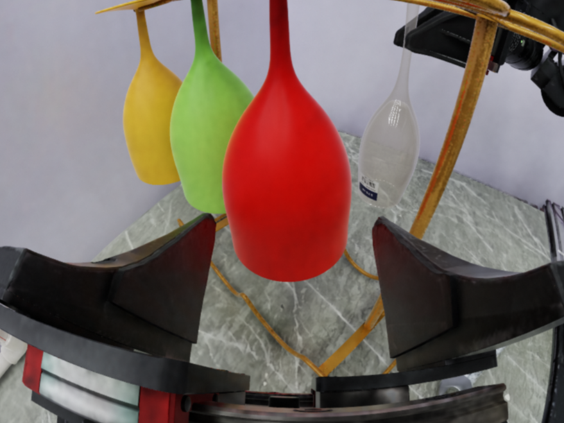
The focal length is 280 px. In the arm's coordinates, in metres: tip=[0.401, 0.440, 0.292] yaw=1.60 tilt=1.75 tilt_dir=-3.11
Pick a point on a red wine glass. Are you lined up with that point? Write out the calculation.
Red wine glass: at (285, 158)
Where the gripper would land if it went straight down: (296, 349)
Error right in the image ≈ -0.002 m
Error up in the image ≈ 0.004 m
Image right, in the arm's axes = (cos(yaw), sin(yaw)) = (cos(1.60), sin(1.60)) = (-0.029, 1.000)
Image up, in the arm's axes = (-sin(yaw), cos(yaw)) = (-1.000, -0.029)
Move = error right × image right + error up × image up = -0.002 × (-0.029, 1.000) + 0.004 × (-1.000, -0.029) = (-0.004, -0.002) m
New position = tip + move = (0.401, 0.440) + (-0.004, -0.002) = (0.397, 0.438) m
Distance to move = √((-0.004)² + (-0.002)²) = 0.004 m
Lined up (within 0.02 m)? 0.004 < 0.02, so yes
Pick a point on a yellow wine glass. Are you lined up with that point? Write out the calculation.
Yellow wine glass: at (159, 168)
Where the gripper would land if it went straight down: (296, 349)
Error right in the image ≈ -0.124 m
Error up in the image ≈ 0.092 m
Image right, in the arm's axes = (cos(yaw), sin(yaw)) = (cos(1.60), sin(1.60)) = (-0.029, 1.000)
Image up, in the arm's axes = (-sin(yaw), cos(yaw)) = (-1.000, -0.029)
Move = error right × image right + error up × image up = -0.124 × (-0.029, 1.000) + 0.092 × (-1.000, -0.029) = (-0.088, -0.127) m
New position = tip + move = (0.401, 0.440) + (-0.088, -0.127) = (0.313, 0.313) m
Distance to move = √((-0.088)² + (-0.127)²) = 0.155 m
Lined up (within 0.02 m)? 0.155 ≥ 0.02, so no
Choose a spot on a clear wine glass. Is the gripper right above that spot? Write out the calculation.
Clear wine glass: at (385, 186)
Where the gripper would land if it went straight down: (296, 349)
Error right in the image ≈ 0.084 m
Error up in the image ≈ 0.099 m
Image right, in the arm's axes = (cos(yaw), sin(yaw)) = (cos(1.60), sin(1.60)) = (-0.029, 1.000)
Image up, in the arm's axes = (-sin(yaw), cos(yaw)) = (-1.000, -0.029)
Move = error right × image right + error up × image up = 0.084 × (-0.029, 1.000) + 0.099 × (-1.000, -0.029) = (-0.101, 0.081) m
New position = tip + move = (0.401, 0.440) + (-0.101, 0.081) = (0.300, 0.521) m
Distance to move = √((-0.101)² + 0.081²) = 0.129 m
Lined up (within 0.02 m)? 0.129 ≥ 0.02, so no
